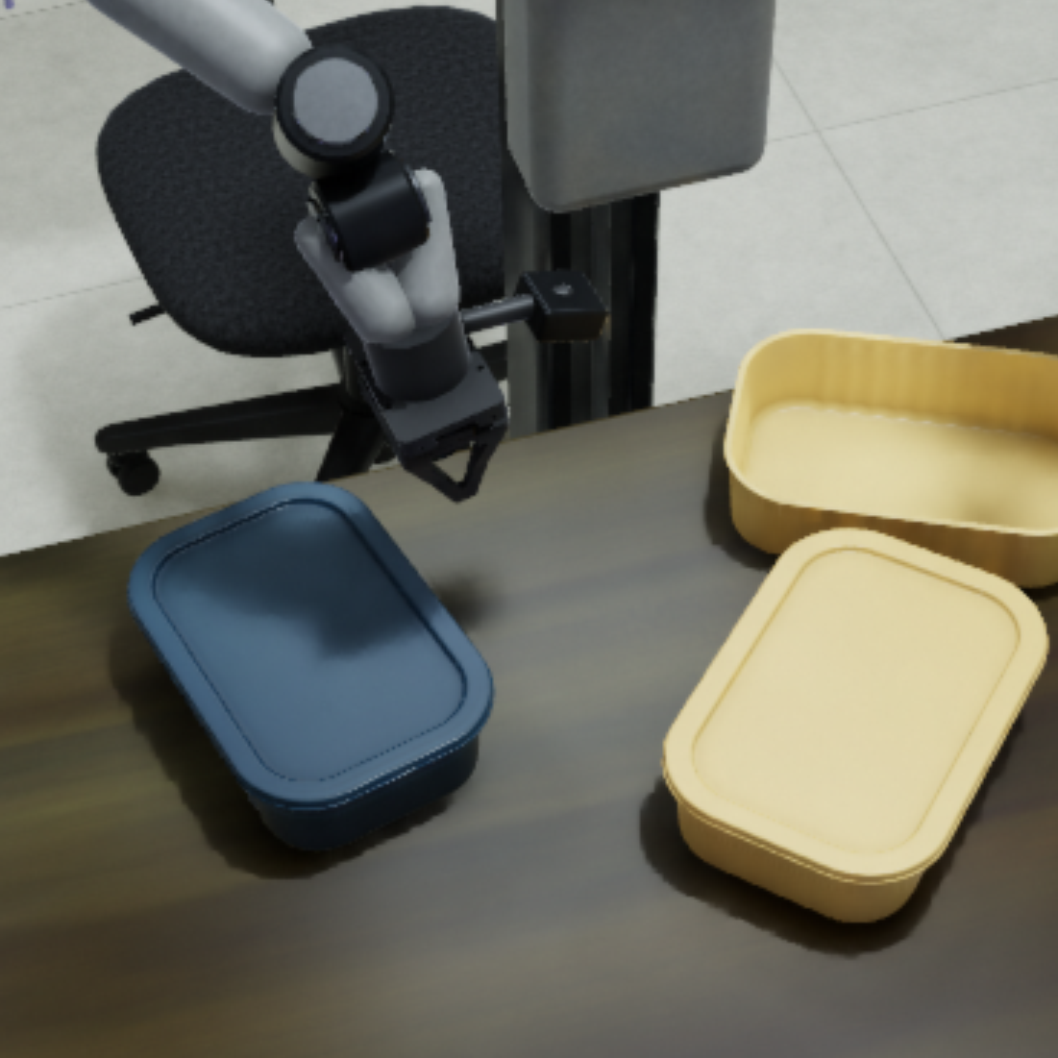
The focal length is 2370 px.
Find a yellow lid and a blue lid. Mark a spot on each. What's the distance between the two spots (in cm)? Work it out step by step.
Yellow lid: pixel (877, 661), depth ≈ 143.1 cm
Blue lid: pixel (266, 603), depth ≈ 150.4 cm
Offset across the image ≈ 37.2 cm
Depth offset = 150.4 − 143.1 = 7.3 cm
Distance = √(offset across the image² + depth offset²) = √(37.2² + 7.3²) = 37.9 cm
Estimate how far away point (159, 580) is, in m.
1.525
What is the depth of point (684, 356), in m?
2.760
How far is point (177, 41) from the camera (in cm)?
126.5
